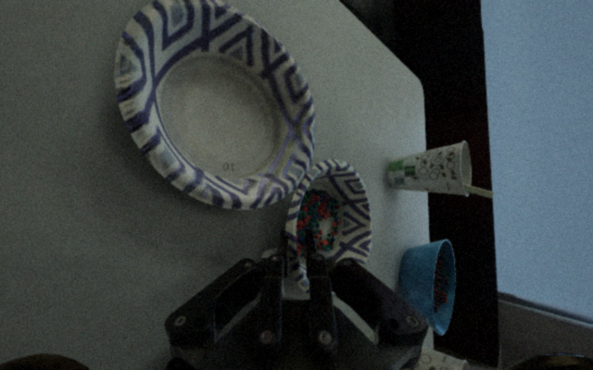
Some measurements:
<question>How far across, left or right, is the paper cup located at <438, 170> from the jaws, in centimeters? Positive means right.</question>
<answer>+21.8</answer>
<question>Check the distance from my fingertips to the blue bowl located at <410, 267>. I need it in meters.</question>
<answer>0.315</answer>
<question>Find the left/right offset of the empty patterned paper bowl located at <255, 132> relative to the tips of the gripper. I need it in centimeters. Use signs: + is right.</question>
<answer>-3.9</answer>
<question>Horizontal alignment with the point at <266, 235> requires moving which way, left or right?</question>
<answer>left</answer>
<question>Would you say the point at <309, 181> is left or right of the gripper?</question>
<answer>right</answer>
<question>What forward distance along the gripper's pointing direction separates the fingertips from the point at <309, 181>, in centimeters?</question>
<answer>2.0</answer>
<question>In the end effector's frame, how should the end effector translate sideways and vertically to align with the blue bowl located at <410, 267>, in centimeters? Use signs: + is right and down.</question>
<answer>(+21.8, +16.6)</answer>
